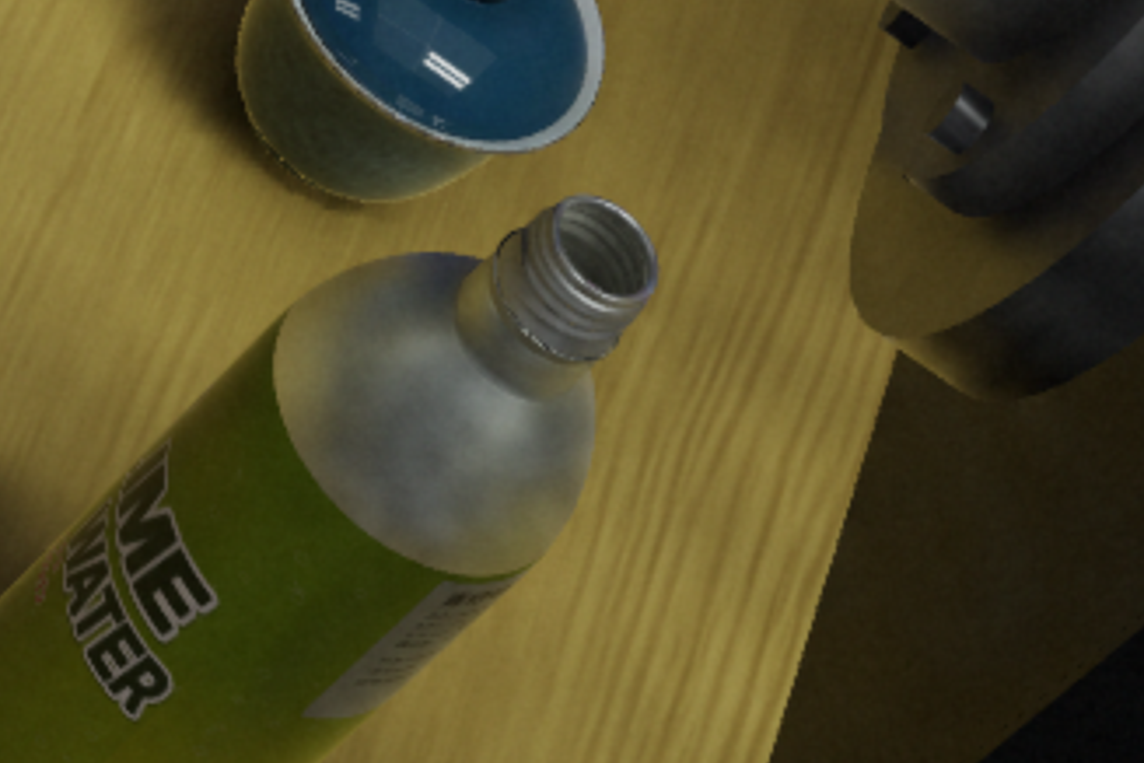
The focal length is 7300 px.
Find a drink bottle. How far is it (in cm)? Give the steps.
Location: (218, 687)
Edge pixels: (182, 415), (430, 663)
Span in the image = √((430 − 182)² + (663 − 415)²) = 351 px
Real span ≈ 6.5 cm
Distance = focal length × real span / span in the image = 7300 × 6.5 / 351 = 135.2 cm
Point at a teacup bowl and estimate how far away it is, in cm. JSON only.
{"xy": [302, 134], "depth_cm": 154.8}
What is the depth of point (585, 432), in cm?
133.6
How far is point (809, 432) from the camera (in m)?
1.615
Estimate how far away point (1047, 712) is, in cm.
93.9
